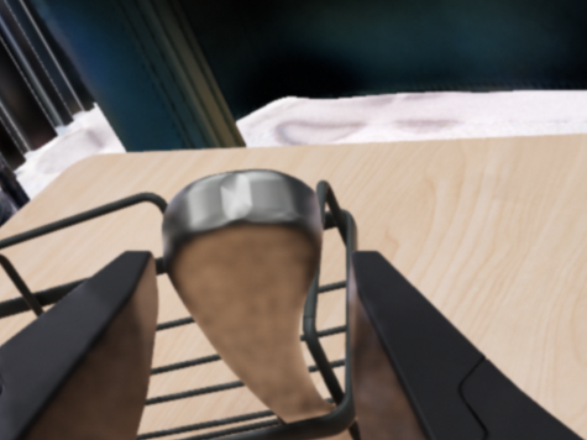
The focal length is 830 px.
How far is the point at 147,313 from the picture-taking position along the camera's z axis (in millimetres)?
117

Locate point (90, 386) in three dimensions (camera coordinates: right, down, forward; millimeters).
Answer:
(-23, 19, 94)

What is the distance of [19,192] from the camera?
121.0 cm

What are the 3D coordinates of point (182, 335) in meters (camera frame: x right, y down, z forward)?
(-0.060, 0.062, 0.445)

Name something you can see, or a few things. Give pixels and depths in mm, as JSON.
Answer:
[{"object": "utensil", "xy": [263, 234], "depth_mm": 81}]

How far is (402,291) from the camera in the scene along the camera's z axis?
4.22 inches

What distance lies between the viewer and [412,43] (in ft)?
4.948

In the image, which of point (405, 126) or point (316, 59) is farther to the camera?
point (405, 126)

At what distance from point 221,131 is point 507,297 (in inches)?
52.54

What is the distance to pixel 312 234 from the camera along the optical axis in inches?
3.29

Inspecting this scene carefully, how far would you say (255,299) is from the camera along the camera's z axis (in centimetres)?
9.9

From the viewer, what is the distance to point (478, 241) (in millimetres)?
416

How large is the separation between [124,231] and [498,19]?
97.0 cm

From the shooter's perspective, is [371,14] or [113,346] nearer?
[113,346]

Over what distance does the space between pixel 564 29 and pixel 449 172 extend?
3.078 feet

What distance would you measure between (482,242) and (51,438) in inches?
13.81

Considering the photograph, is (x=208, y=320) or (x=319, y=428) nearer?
(x=208, y=320)

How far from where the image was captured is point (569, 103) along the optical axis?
1.685 metres
